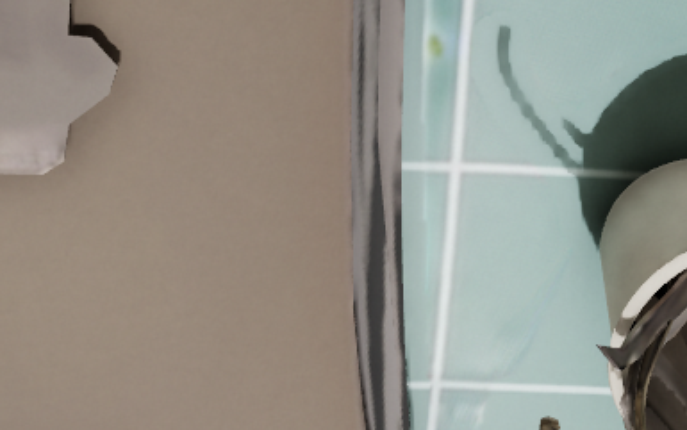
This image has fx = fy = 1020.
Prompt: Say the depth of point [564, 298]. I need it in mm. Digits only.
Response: 237

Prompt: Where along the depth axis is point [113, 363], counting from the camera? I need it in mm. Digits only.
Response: 214

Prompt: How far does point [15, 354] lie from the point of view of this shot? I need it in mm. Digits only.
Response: 213

